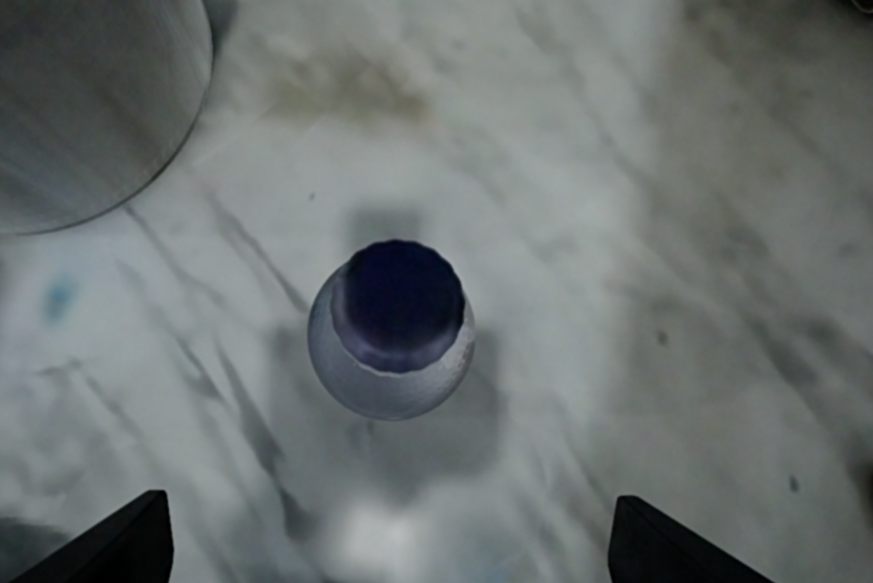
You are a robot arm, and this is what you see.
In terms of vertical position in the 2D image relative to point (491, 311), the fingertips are further down.
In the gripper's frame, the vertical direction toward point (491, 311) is down.
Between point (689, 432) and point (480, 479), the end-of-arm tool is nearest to point (480, 479).
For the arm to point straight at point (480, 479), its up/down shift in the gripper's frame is 6.4 inches down.
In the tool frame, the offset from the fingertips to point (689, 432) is 6.7 inches right, 5.6 inches down and 8.9 inches forward.
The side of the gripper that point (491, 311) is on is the right.
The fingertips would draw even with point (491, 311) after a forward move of 10.4 inches.
